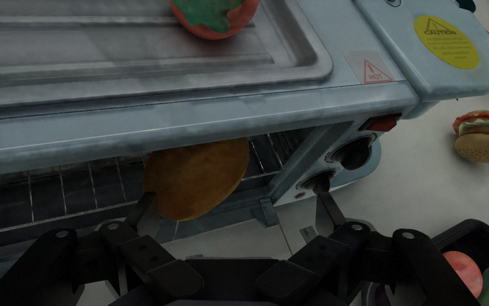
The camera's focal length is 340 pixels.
What is the distance that the fingertips are from the wire rack @ (69, 215) (millimetres)? 123 mm.
What is the distance that the fingertips are from the point at (362, 89) (millimetres)? 109 mm.
What is the distance that the fingertips are from the point at (452, 256) (millimetres)? 309 mm.
What is the distance that the fingertips are from the point at (385, 75) (millimetres)? 138 mm.
